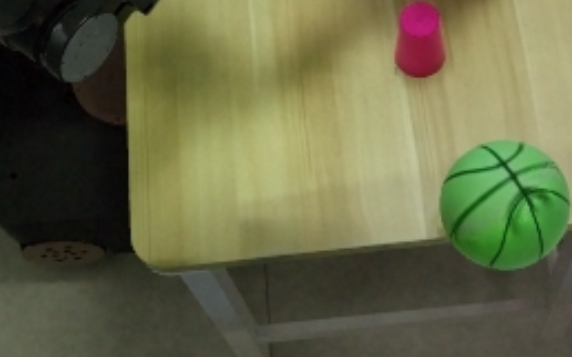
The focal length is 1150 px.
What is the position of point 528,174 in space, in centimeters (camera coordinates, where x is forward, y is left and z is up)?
(110.6, -23.6, 0.4)

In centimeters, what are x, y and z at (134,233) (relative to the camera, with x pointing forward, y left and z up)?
(126.7, 16.5, -6.0)

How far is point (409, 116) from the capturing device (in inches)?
50.39

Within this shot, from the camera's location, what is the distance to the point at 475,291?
1955mm

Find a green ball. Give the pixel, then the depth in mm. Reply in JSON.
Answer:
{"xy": [522, 189], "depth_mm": 1100}

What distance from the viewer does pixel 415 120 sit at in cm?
127.7

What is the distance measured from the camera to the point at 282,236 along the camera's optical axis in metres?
1.247

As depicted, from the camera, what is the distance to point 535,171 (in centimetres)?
110.9

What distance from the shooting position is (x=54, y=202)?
1833 mm

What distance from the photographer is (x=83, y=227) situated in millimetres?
1855

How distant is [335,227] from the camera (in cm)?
124.4
